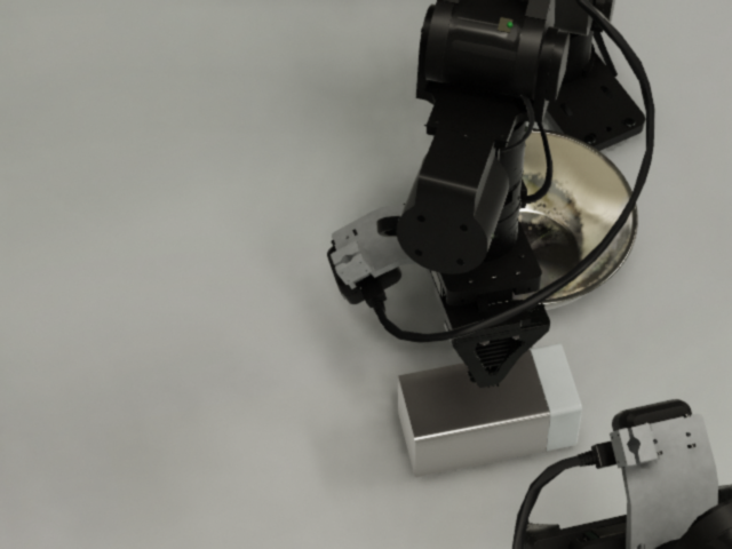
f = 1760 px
The point at [98, 456] is how far from the camera in m? Just the number. Answer: 1.34
At what distance from the camera does the rectangular box at [551, 382] appear in m? Just the number. Answer: 1.30
depth from camera for the point at [128, 154]
(Unit: m) Just the number. Answer: 1.50
Need depth of the point at [595, 207] from the camera. (Unit: m) Just the number. Answer: 1.43
